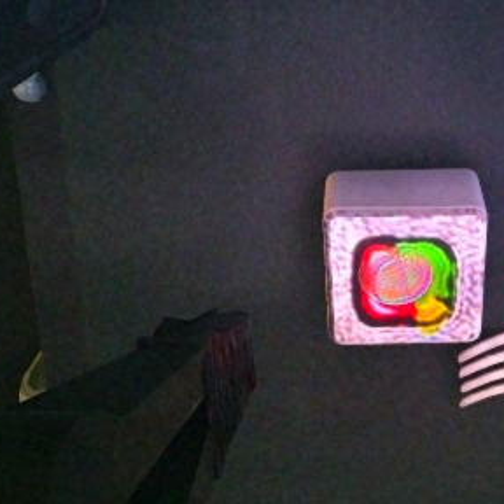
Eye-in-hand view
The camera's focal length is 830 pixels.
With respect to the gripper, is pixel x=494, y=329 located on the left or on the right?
Right.

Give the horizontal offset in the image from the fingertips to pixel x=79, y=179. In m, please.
0.082 meters to the left.

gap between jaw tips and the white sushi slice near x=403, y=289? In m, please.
0.037 meters.

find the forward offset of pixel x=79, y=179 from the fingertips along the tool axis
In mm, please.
54 millimeters.

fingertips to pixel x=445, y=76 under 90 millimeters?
Yes.

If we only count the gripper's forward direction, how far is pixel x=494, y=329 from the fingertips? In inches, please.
2.6 inches.

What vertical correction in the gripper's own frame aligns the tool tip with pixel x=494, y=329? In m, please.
0.029 meters down.

